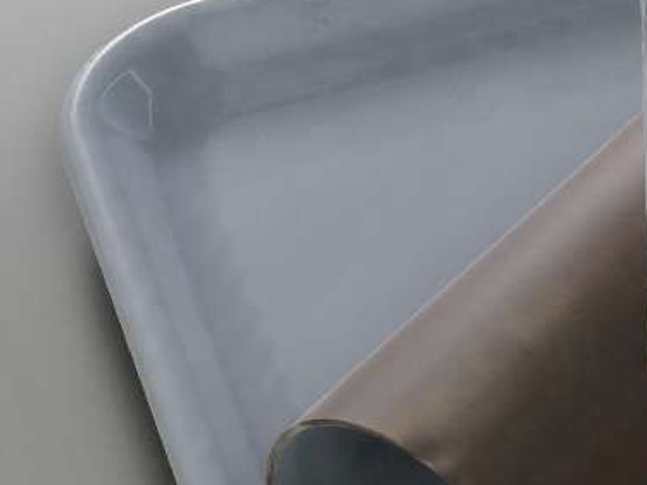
Let me check the distance from point (451,99) to point (57,328). (in inches)
=> The estimated distance from point (57,328) to point (451,99) is 3.2 inches.
whats closer to the camera point (57,328) or point (397,434)
=> Weighing point (57,328) against point (397,434) for camera distance, the nearer is point (397,434).
Depth of point (466,213) from the viewer (inches)?
=> Judging by eye, point (466,213) is 23.3 inches from the camera.
What's the camera-distance offset of point (451,99) beyond point (628,302) (inches)?
=> The additional distance from the camera to point (451,99), beyond point (628,302), is 4.9 inches.
So how far away from us is point (320,104) in this picture (inches)?
=> The z-distance from the camera to point (320,104) is 24.3 inches.
I want to know how far point (397,434) is from point (466,213). (in inches)
=> Measured point to point, point (397,434) and point (466,213) are 4.8 inches apart.
